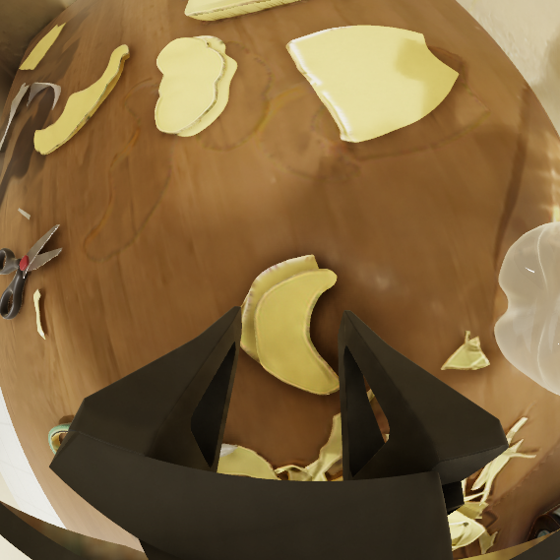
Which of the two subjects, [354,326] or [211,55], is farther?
[211,55]

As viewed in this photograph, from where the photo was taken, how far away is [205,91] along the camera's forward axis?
15.0 cm

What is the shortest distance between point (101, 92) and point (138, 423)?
0.848 feet

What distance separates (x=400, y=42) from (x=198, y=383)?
8.78 inches

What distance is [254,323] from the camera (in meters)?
0.136

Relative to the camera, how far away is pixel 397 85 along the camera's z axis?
0.131m

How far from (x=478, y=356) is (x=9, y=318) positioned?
0.364 meters

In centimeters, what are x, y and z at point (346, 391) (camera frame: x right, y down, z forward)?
(2.4, 4.0, 9.4)

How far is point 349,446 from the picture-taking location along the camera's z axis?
82 mm

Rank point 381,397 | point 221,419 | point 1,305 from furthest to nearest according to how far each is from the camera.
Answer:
point 1,305 → point 221,419 → point 381,397

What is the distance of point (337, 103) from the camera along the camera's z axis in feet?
0.451

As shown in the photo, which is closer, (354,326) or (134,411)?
(134,411)

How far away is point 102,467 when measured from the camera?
0.034 meters

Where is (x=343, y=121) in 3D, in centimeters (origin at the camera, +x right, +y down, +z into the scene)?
(3.6, -8.8, 13.6)

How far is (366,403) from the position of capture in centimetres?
9.1

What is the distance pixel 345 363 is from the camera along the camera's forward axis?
3.92 inches

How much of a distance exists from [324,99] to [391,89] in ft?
0.141
